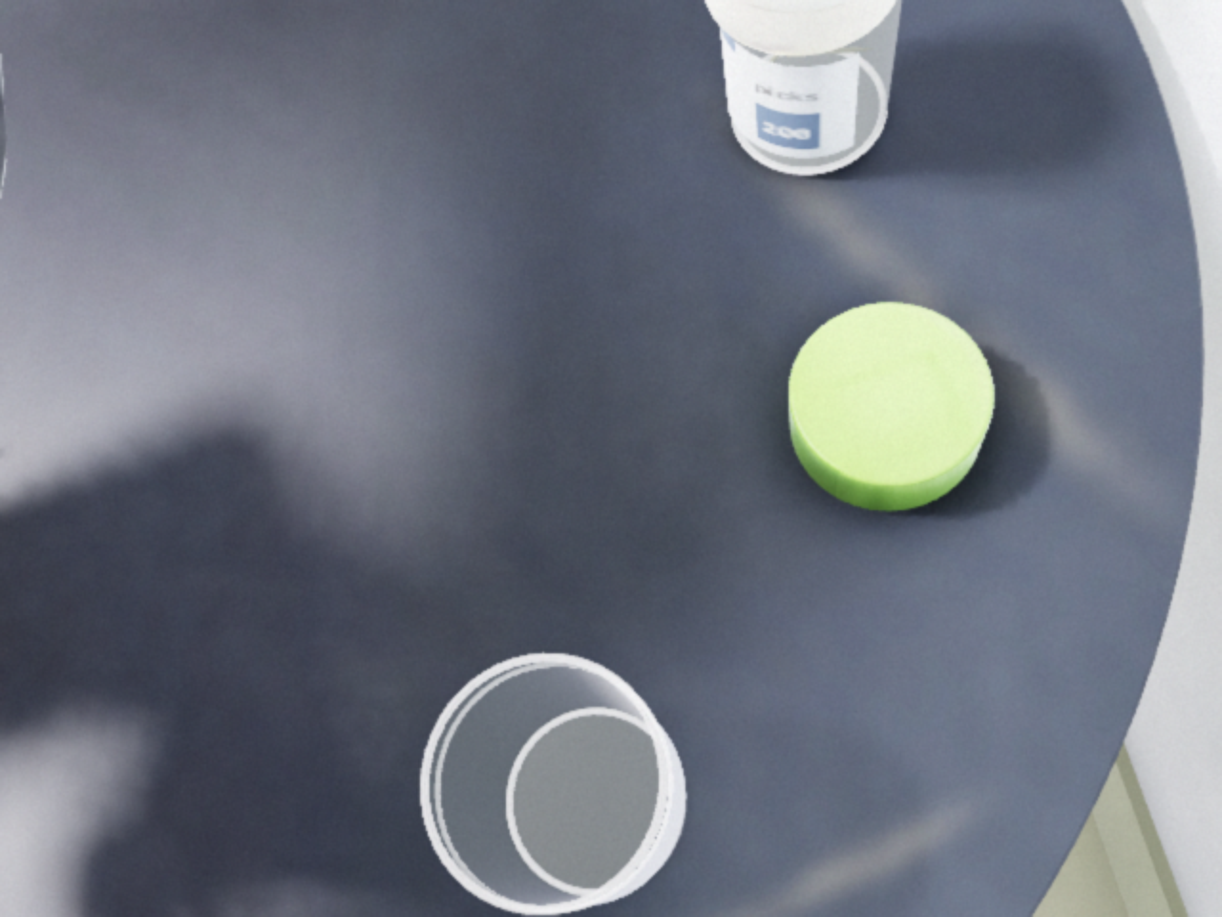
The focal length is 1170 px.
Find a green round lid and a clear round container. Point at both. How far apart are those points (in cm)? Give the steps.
Green round lid: pixel (879, 409), depth ≈ 28.6 cm
Clear round container: pixel (547, 822), depth ≈ 28.6 cm
Gap across the image ≈ 13.0 cm
Depth gap = 28.6 - 28.6 = 0.0 cm
Straight-line distance = √(gap across the image² + depth gap²) = √(13.0² + 0.0²) = 13.0 cm
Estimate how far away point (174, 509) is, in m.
0.333
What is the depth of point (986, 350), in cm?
31.1
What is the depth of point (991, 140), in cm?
33.2
